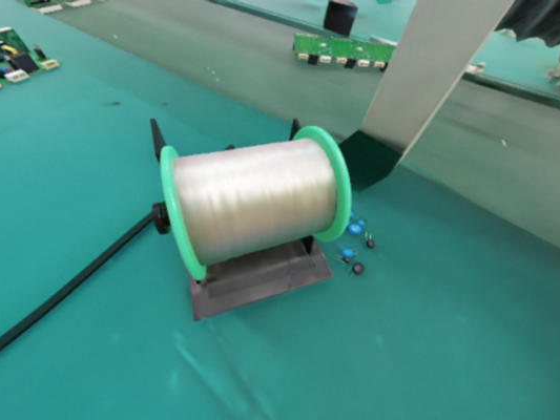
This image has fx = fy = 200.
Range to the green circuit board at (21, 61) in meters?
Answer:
0.22 m
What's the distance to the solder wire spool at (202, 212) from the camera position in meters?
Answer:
0.07 m
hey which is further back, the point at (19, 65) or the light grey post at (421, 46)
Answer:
the point at (19, 65)
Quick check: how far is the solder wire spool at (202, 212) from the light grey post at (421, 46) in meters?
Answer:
0.13 m
